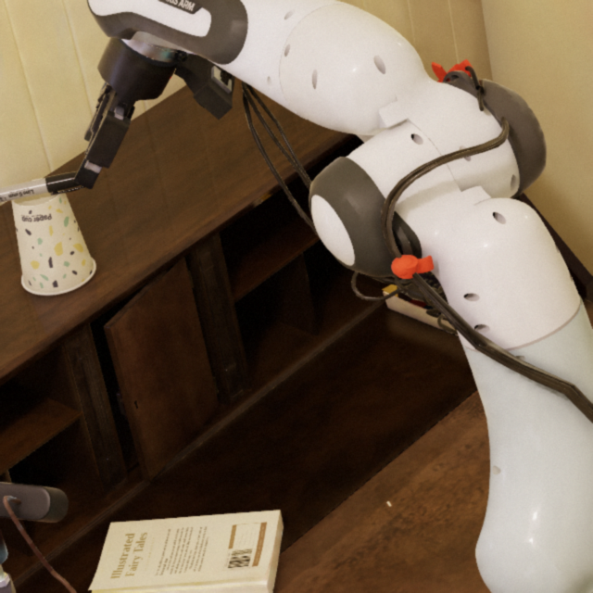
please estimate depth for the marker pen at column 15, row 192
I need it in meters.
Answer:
2.56 meters
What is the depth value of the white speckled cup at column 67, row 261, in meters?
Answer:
2.59 meters
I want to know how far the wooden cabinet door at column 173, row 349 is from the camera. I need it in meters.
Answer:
2.69 meters
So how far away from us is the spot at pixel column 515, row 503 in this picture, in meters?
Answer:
1.97 meters
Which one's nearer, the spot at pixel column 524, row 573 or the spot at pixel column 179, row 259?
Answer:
The spot at pixel column 524, row 573
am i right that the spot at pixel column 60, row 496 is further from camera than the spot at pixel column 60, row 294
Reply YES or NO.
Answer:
NO
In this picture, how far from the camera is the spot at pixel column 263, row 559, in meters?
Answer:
2.51 meters
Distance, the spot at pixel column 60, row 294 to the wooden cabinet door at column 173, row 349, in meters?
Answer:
0.17 meters
